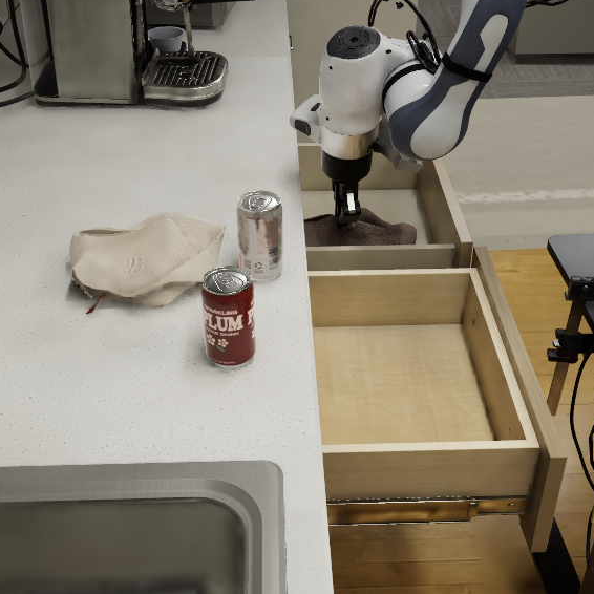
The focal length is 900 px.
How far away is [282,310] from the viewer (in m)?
1.114

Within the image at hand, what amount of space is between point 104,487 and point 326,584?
0.239m

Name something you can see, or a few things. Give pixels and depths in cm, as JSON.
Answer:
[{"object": "silver soda can", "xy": [266, 229], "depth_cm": 111.5}, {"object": "beige cloth", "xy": [163, 269], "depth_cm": 109.9}, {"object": "drip tray", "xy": [199, 91], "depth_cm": 158.7}, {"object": "red soda can", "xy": [237, 314], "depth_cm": 97.5}]

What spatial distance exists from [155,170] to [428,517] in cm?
69.6

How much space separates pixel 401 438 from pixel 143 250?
1.317ft

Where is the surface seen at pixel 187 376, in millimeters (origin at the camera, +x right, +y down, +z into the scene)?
(-123, 88, 1011)

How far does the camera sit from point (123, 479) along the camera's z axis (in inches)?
34.54

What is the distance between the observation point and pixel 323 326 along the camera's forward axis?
4.405 feet

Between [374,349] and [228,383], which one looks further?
[374,349]

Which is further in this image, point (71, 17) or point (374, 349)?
point (71, 17)

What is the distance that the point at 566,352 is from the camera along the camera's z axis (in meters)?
1.300

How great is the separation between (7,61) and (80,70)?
0.325m

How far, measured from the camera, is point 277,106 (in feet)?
5.335

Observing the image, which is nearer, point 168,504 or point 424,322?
point 168,504

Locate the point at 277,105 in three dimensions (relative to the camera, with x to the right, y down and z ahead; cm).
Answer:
(-3.5, -34.6, 163.0)

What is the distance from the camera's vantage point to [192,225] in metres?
1.222

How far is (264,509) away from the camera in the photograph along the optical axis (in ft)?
2.773

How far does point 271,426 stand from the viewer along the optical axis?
3.098ft
